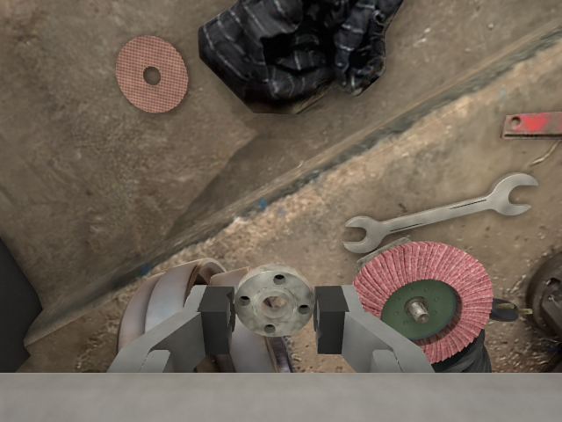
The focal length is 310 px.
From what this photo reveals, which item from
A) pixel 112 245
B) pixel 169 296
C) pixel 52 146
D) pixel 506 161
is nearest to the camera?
pixel 169 296

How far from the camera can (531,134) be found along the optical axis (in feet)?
0.839

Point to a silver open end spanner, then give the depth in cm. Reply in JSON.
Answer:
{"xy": [504, 187], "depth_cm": 26.8}

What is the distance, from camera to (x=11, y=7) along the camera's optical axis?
26.6 centimetres

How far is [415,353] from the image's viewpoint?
82 millimetres

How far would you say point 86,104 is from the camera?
0.291 m

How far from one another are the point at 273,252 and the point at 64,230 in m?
0.226

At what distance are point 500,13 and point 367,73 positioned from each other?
14.3 centimetres

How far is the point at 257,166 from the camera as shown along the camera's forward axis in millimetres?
311

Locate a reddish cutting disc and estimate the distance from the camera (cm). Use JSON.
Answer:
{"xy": [140, 48], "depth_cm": 27.3}

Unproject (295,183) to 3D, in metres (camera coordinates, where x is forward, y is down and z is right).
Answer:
(0.282, -0.025, 0.013)

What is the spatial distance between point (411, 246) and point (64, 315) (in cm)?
33.8

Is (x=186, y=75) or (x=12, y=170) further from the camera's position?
(x=12, y=170)

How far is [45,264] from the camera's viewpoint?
0.344 metres

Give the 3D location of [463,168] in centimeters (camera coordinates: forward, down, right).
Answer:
(26.8, -3.6, 15.6)

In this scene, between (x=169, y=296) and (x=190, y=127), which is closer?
(x=169, y=296)

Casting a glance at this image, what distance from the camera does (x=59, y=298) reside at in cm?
35.4

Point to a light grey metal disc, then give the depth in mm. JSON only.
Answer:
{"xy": [259, 290], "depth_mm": 115}

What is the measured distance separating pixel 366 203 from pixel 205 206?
0.160m

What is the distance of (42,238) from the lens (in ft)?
1.098
